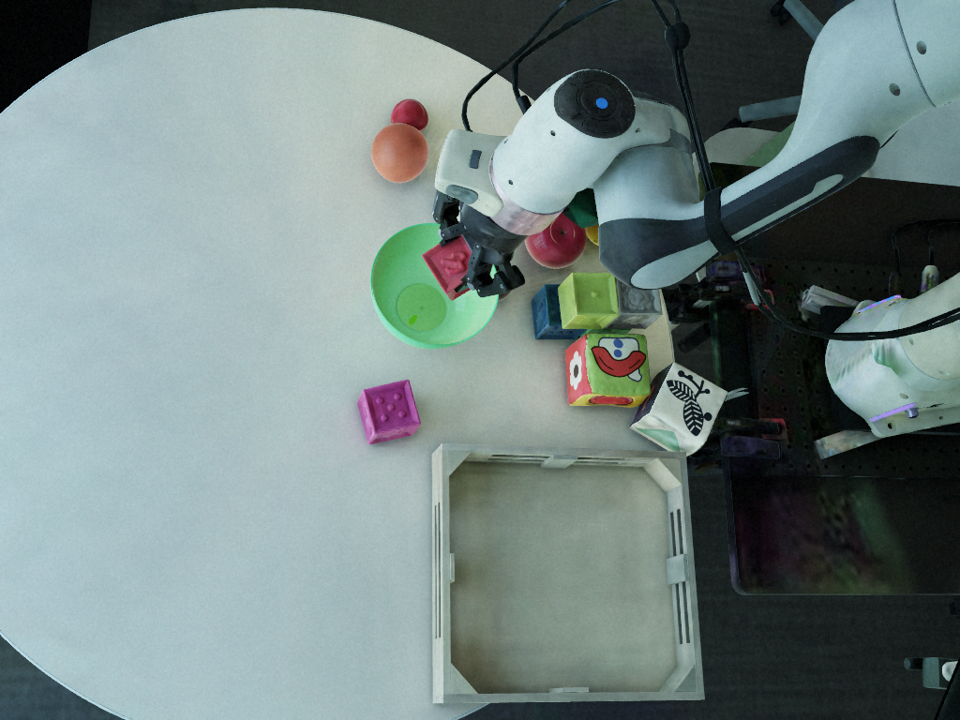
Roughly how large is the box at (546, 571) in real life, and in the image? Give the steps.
Physical size ≈ 30.6 cm
Opposite edges: (432, 573), (694, 570)
Size in the image = √((694 - 432)² + (573 - 570)²) = 262 px
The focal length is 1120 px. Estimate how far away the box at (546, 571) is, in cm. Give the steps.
Distance from the camera = focal length · physical size / size in the image = 1120 · 30.6 / 262 = 130.8 cm
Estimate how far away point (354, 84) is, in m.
1.437
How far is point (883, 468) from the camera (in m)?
1.491
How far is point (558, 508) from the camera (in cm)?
132.9
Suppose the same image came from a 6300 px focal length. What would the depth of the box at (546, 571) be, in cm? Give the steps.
Distance from the camera = focal length · physical size / size in the image = 6300 · 30.6 / 262 = 735.8 cm
